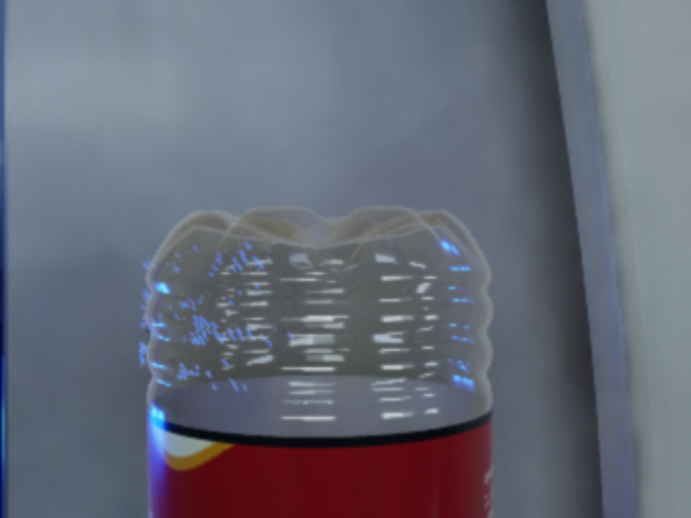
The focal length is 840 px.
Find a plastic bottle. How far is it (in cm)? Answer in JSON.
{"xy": [333, 422], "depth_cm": 12.9}
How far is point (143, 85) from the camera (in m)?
0.20
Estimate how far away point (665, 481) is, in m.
0.16
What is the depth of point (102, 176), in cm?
20.0
